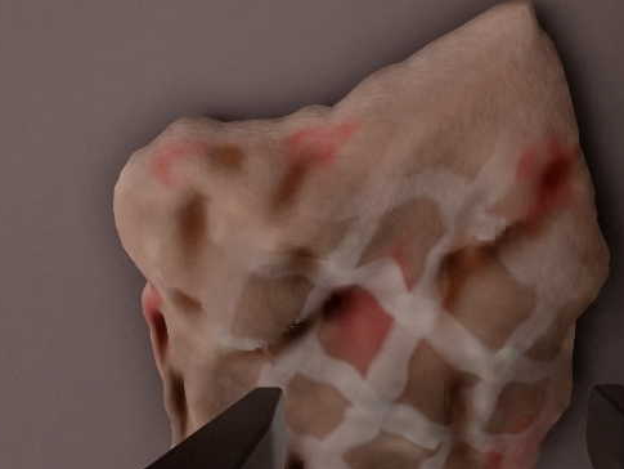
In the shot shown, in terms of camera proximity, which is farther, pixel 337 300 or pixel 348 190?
pixel 337 300

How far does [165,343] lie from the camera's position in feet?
0.453

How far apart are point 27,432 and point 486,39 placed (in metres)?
0.129

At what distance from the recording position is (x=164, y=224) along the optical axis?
0.405 feet

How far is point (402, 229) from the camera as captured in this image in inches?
4.80

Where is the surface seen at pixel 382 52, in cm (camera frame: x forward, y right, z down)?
(13.6, 1.4, -3.5)

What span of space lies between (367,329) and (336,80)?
0.157 feet

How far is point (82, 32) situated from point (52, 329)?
63mm

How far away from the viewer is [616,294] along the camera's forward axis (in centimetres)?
14.8

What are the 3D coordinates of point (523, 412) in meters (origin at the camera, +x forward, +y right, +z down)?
(0.133, 0.039, 0.033)

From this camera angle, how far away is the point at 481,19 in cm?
12.5

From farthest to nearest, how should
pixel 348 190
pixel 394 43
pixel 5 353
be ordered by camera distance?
pixel 5 353 → pixel 394 43 → pixel 348 190

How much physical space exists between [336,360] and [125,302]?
0.166ft

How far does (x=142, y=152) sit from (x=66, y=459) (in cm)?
7.7

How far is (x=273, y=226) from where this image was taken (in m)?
0.115

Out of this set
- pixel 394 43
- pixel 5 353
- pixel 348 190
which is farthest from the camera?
pixel 5 353

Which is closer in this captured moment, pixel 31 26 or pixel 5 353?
pixel 31 26

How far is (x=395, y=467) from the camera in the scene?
0.447ft

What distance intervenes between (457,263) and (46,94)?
3.35 inches

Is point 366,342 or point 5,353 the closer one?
point 366,342

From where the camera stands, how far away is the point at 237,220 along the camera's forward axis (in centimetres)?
11.9

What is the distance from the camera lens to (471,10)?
0.437ft

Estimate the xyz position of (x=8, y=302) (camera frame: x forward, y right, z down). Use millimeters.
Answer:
(154, -64, 14)
